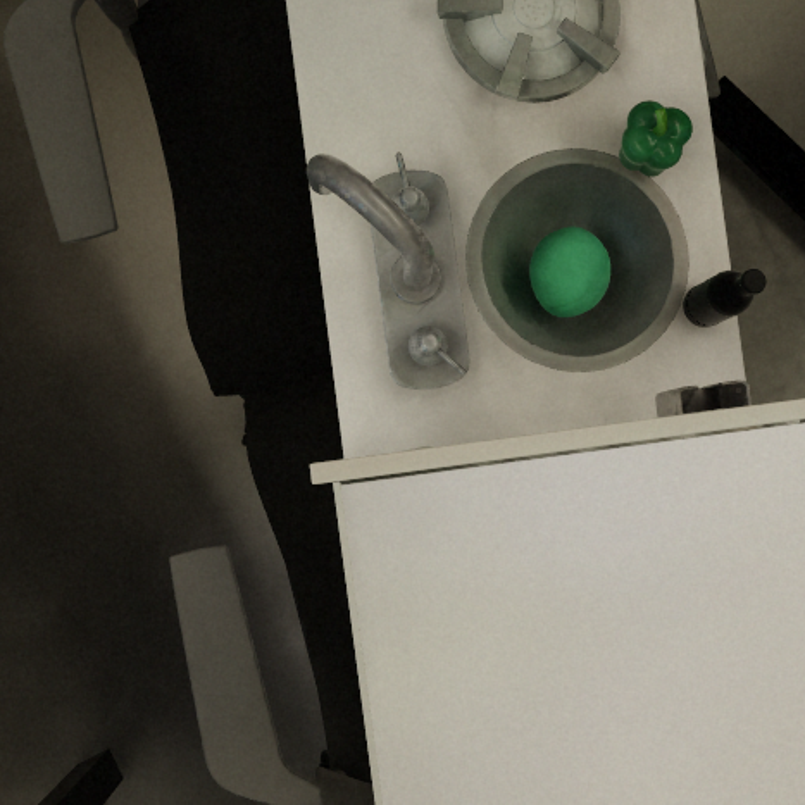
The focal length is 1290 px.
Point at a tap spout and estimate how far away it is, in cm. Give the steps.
Pixel: (368, 197)
Edge pixels: (314, 155), (430, 274)
Span in the image = sqrt((430 - 314)**2 + (274 - 155)**2) = 166 px
True span ~ 10.5 cm
Depth = focal length * true span / span in the image = 1290 * 10.5 / 166 = 81.6 cm
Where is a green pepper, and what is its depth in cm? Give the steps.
Pixel: (643, 152)
Edge pixels: (624, 129), (682, 148)
Span in the image = sqrt((682 - 624)**2 + (148 - 129)**2) = 61 px
True span ~ 4.3 cm
Depth = focal length * true span / span in the image = 1290 * 4.3 / 61 = 90.9 cm
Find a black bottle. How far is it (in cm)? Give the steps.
Pixel: (717, 293)
Edge pixels: (715, 276), (734, 315)
Span in the image = sqrt((734 - 715)**2 + (315 - 276)**2) = 43 px
True span ~ 3.0 cm
Depth = focal length * true span / span in the image = 1290 * 3.0 / 43 = 90.0 cm
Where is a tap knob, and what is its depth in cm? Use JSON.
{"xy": [435, 343], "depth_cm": 86.8}
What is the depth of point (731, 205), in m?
1.879
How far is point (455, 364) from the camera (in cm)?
87.6
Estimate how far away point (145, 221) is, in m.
1.779
